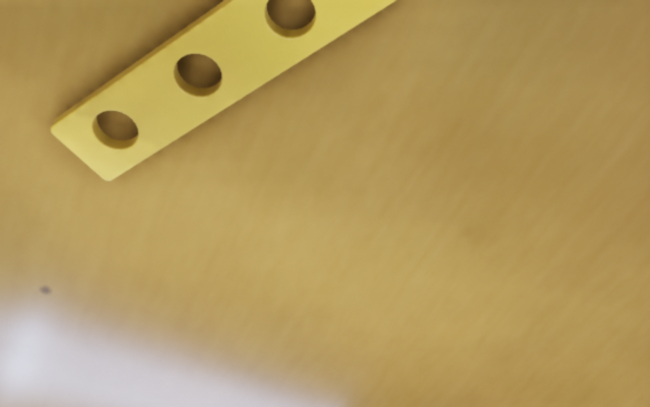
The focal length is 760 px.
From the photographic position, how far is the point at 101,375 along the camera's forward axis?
0.281 m

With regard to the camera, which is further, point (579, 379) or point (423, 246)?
point (579, 379)

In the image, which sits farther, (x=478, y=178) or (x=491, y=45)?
(x=478, y=178)

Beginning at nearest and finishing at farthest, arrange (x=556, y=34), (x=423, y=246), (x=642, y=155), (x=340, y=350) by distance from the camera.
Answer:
(x=556, y=34)
(x=642, y=155)
(x=423, y=246)
(x=340, y=350)

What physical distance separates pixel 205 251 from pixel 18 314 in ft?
0.243

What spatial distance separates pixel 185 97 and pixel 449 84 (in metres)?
0.070

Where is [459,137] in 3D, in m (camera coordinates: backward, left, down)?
(-0.213, -0.038, -0.018)

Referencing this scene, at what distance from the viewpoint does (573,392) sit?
10.97 inches

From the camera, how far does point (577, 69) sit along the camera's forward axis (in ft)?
0.652

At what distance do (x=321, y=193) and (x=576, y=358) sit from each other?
114 millimetres

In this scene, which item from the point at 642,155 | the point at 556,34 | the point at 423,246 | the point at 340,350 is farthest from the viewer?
the point at 340,350

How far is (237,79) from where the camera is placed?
0.198m

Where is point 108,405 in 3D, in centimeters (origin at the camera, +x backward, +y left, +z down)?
(-29.1, 8.3, 7.7)

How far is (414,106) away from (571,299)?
9.2 centimetres

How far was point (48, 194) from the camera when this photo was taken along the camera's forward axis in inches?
9.03

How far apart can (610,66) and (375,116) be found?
0.206 feet

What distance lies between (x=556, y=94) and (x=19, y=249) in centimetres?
17.0

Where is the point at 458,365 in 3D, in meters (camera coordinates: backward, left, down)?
(-0.272, -0.048, 0.058)

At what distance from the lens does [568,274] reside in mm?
243

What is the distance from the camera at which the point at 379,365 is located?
0.895ft

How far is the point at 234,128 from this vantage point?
213 millimetres

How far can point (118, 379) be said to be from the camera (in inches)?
11.08

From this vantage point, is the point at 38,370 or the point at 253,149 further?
the point at 38,370
